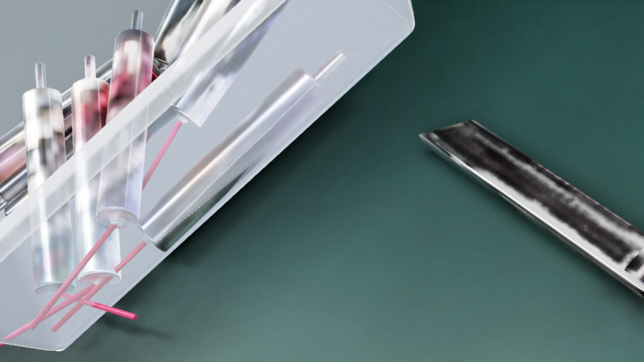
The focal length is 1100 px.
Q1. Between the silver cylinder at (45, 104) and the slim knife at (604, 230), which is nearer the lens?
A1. the slim knife

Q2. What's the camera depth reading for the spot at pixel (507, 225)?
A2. about 244 millimetres

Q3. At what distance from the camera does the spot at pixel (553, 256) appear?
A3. about 233 millimetres

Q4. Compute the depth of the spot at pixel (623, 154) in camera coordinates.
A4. about 238 millimetres

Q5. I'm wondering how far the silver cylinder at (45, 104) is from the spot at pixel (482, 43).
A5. about 126 millimetres

